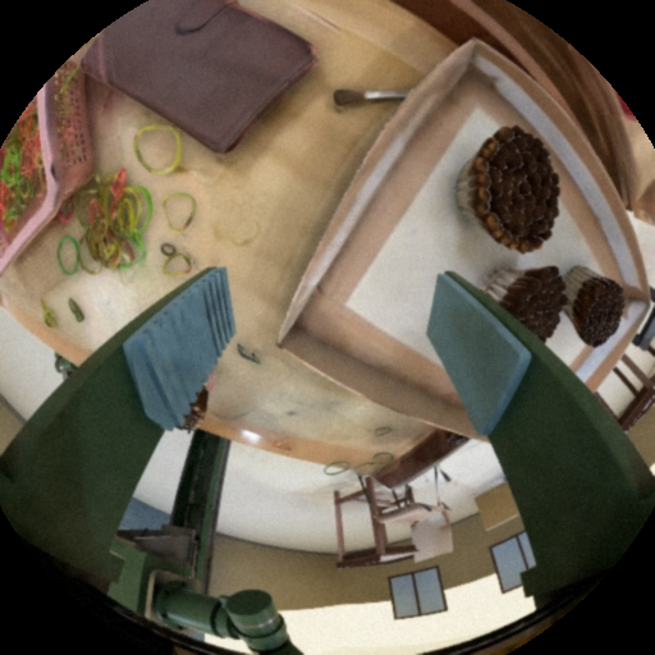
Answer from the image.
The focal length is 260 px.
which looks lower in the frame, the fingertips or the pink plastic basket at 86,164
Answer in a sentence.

The fingertips are lower in the frame.

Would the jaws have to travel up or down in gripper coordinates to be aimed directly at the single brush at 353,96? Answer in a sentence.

In the end effector's frame, pointing straight at the single brush at 353,96 requires the gripper to move up.

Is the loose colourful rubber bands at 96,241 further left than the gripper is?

yes

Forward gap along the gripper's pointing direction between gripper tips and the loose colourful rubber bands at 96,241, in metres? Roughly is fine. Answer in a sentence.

Only counting the approach direction, the loose colourful rubber bands at 96,241 is forward of the fingertip plane by 0.08 m.

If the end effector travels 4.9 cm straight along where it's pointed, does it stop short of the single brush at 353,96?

yes

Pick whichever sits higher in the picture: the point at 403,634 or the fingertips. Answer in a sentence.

The fingertips are higher in the picture.

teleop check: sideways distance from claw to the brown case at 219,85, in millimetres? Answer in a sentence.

Measured sideways from the fingers, the position of the brown case at 219,85 is 64 mm to the left.

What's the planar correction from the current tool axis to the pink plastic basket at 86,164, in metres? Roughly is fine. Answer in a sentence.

The in-plane displacement from the gripper axis to the pink plastic basket at 86,164 amounts to 0.18 m to the left and 0.09 m up.

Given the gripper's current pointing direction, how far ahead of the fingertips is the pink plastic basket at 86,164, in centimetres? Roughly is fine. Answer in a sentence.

For the fingertips to be even with the pink plastic basket at 86,164, the arm must advance 7 cm.

